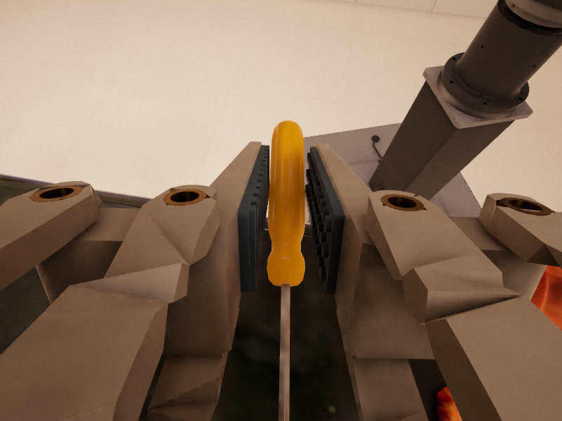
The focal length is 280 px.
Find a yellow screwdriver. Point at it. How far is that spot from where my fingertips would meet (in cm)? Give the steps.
Where the fingertips would meet: at (287, 171), depth ≈ 10.2 cm
Yellow screwdriver: at (287, 219), depth ≈ 9.5 cm
Ahead = object depth − fingertip depth = 9.5 − 10.2 = -0.7 cm
Right of the fingertips ≈ 0.0 cm
Down from the fingertips ≈ 1.7 cm
Total distance = √(ahead² + right² + down²) = √((-0.7)² + 0.0² + 1.7²) = 1.8 cm
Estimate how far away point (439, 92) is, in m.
0.48
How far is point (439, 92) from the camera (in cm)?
47.7
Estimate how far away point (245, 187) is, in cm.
6.0
